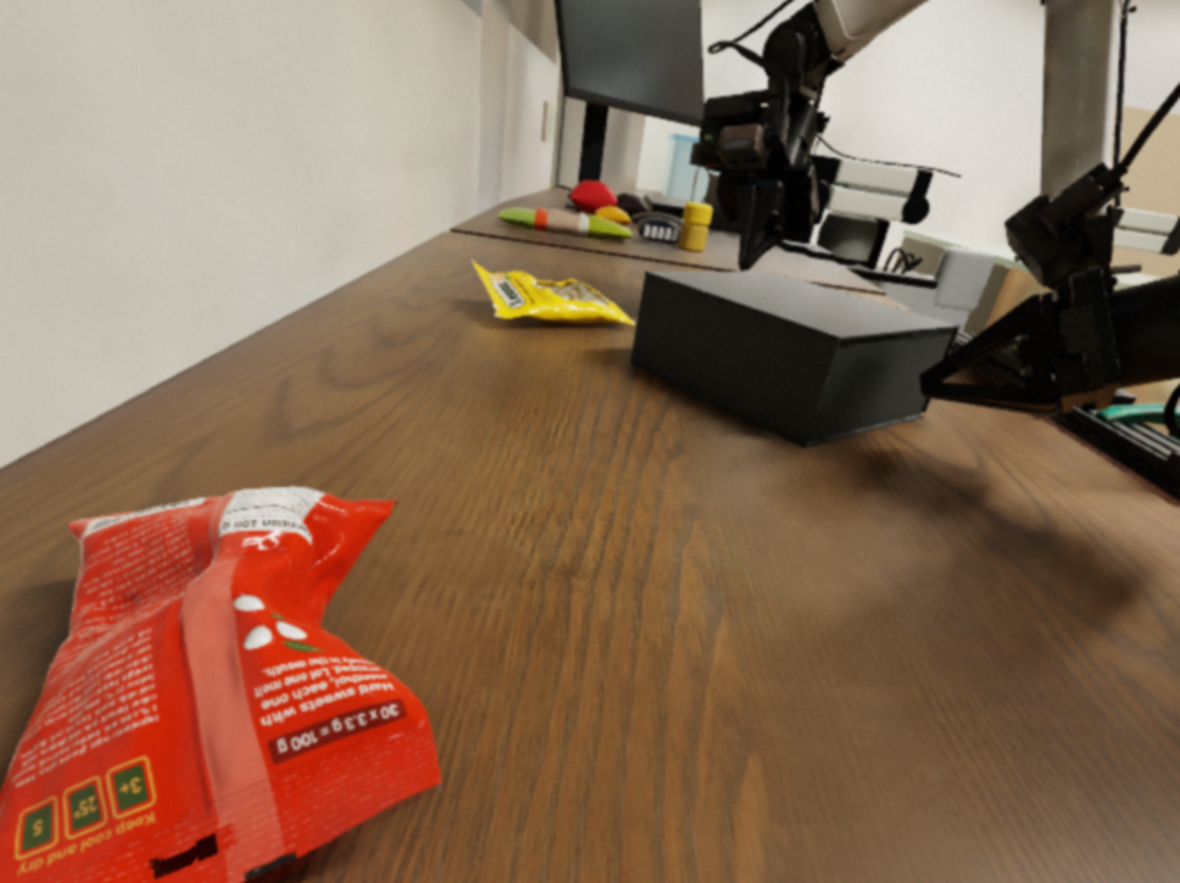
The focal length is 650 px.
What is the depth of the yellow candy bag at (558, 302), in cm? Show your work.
Real span: about 16.2 cm
Opposite edges: (485, 288), (627, 315)
Apparent span = sqrt((627 - 485)^2 + (315 - 288)^2) = 145 px
Distance = focal length * real span / apparent span = 650 * 16.2 / 145 = 72.6 cm
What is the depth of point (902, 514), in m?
0.409
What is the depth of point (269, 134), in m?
0.651
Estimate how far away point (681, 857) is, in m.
0.189
